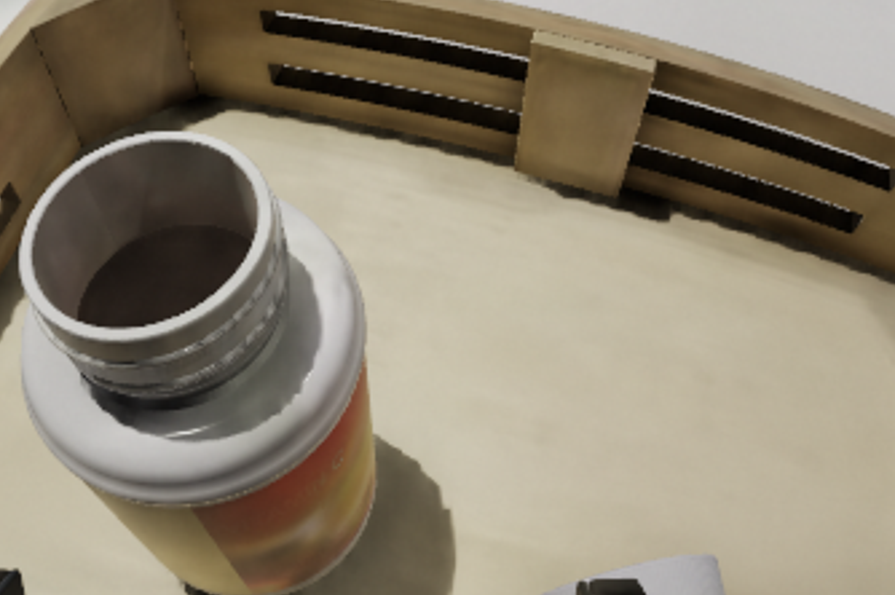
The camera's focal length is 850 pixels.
I'm curious how wide the bottle is.
Answer:
0.05 metres.
